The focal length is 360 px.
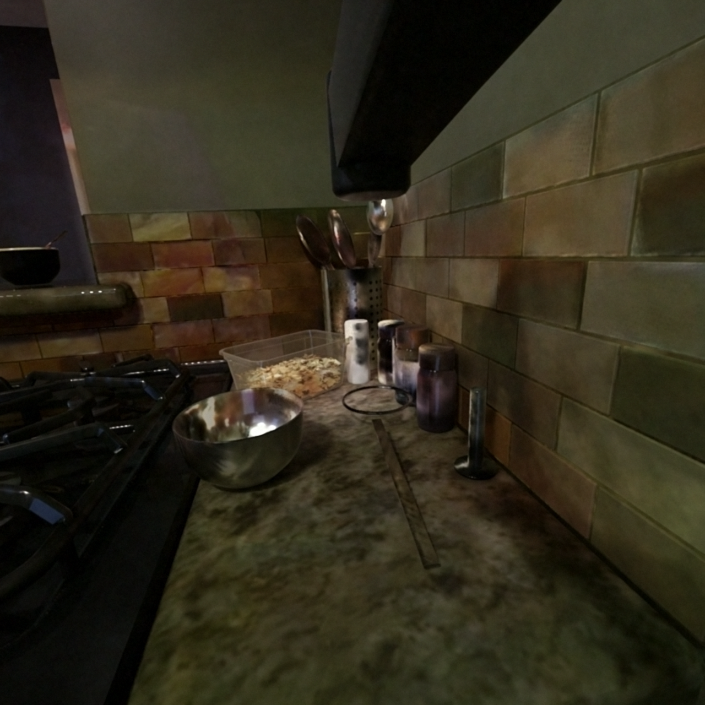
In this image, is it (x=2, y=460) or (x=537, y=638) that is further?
(x=2, y=460)

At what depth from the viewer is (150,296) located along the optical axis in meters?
0.672

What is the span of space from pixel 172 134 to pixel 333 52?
318 mm

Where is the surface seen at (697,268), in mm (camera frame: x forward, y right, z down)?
(176, 167, -41)

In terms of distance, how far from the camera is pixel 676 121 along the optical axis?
0.586ft

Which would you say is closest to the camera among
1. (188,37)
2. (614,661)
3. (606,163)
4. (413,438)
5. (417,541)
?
(614,661)

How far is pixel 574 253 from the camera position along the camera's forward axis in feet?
0.808

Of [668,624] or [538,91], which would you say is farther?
[538,91]

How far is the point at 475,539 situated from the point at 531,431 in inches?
4.06

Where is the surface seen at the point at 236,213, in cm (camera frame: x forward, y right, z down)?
(66.9, -21.4, -25.6)

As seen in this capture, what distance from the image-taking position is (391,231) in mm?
616

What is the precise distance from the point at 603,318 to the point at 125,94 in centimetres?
76.3

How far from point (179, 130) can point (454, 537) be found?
0.733 meters

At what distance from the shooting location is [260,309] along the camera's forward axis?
71.8 cm

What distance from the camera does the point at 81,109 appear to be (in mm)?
593

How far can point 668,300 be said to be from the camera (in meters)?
0.191

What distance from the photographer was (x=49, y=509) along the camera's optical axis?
0.250 m
